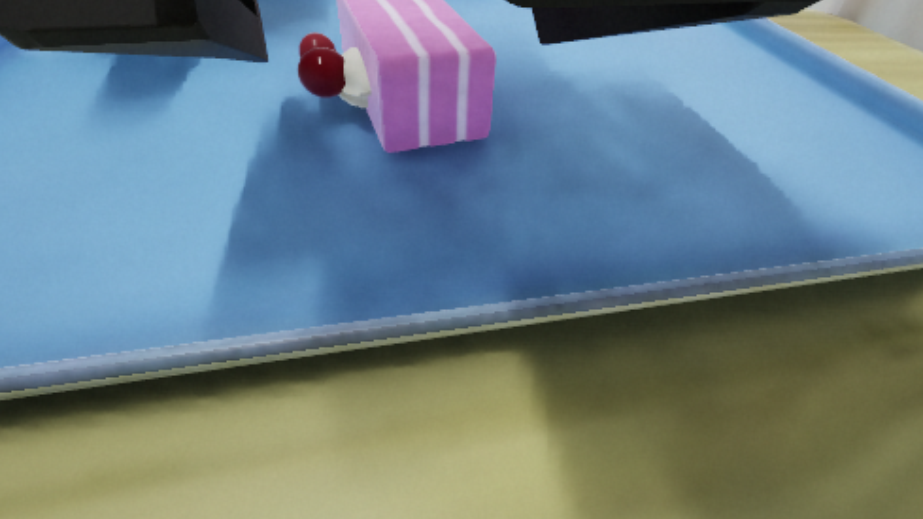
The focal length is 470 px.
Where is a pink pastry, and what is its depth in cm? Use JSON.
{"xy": [444, 78], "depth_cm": 11.6}
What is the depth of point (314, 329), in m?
0.07
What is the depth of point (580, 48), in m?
0.20
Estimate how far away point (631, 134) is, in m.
0.14
